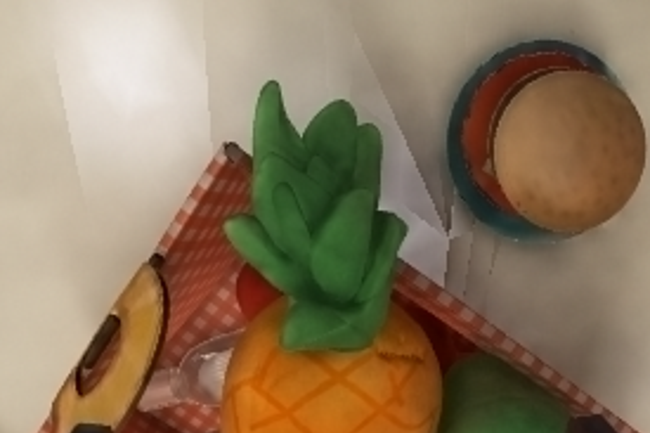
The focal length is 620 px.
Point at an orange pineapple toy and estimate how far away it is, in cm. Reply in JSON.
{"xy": [325, 393], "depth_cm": 18.8}
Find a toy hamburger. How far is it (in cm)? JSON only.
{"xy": [582, 131], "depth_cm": 22.9}
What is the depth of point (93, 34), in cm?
29.4
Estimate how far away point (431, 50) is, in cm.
29.5
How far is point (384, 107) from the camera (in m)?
0.299
